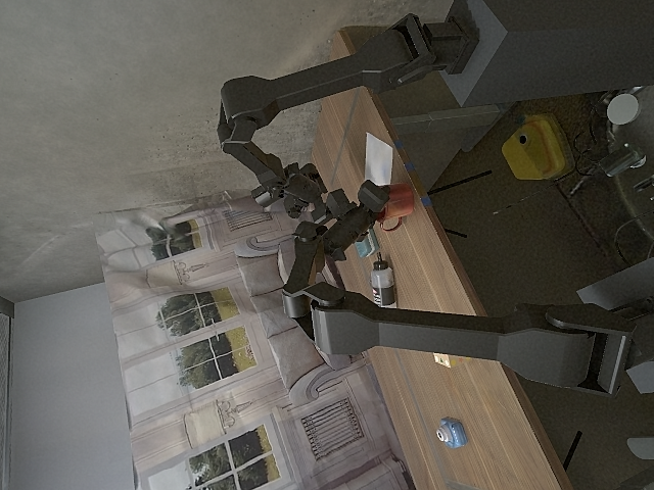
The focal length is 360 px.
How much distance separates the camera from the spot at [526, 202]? 1.62 m.
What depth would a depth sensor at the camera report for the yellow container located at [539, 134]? It's about 1.40 m away.
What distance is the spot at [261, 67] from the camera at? The camera is 1.13 m from the spot at [261, 67].
